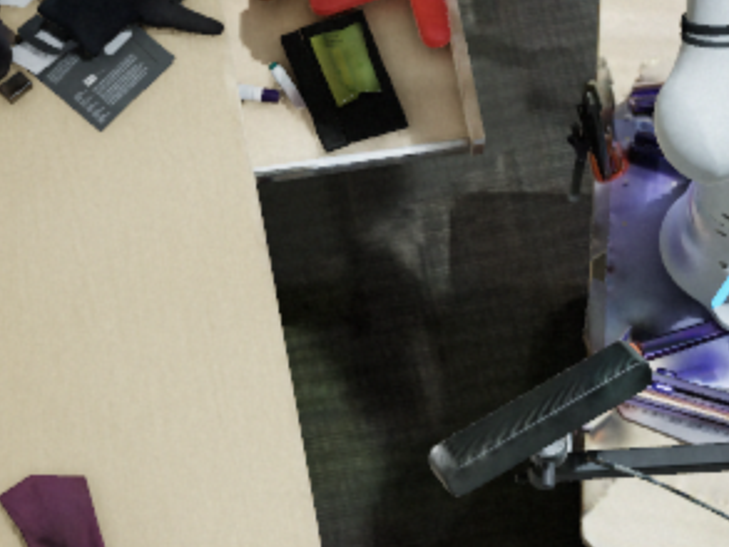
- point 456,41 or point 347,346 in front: point 456,41
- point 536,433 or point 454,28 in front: point 536,433
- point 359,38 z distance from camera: 220 cm
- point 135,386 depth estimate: 195 cm
